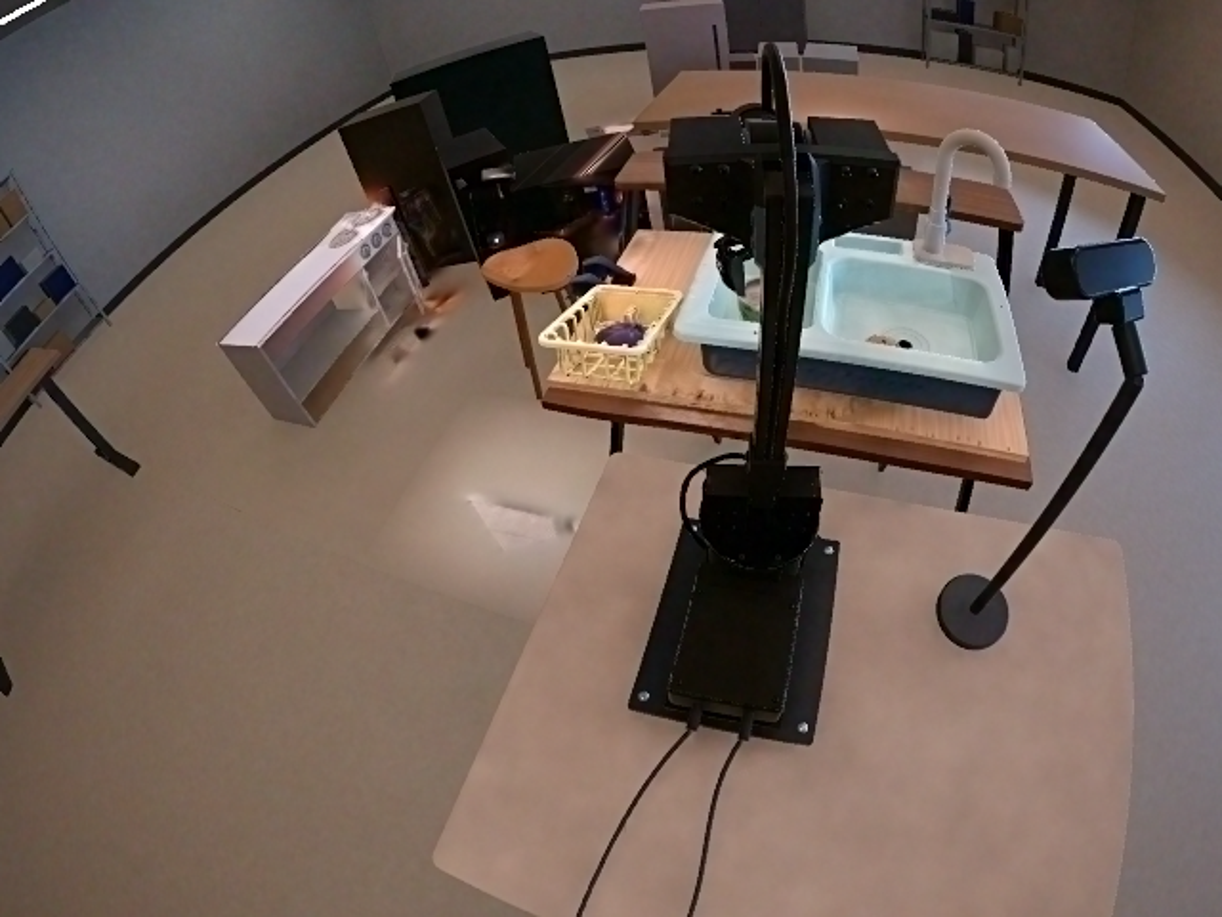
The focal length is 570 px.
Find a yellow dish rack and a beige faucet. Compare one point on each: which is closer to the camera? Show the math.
Yellow dish rack: pixel (623, 306), depth ≈ 73.7 cm
Beige faucet: pixel (940, 211), depth ≈ 56.8 cm
Comparison: 56.8 < 73.7
Closer to the camera: beige faucet
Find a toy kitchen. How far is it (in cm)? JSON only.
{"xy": [293, 381], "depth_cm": 195.3}
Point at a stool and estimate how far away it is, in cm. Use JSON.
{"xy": [541, 262], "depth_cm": 148.5}
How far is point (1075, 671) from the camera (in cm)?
37.5
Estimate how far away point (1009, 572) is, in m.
0.366
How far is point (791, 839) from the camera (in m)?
0.358
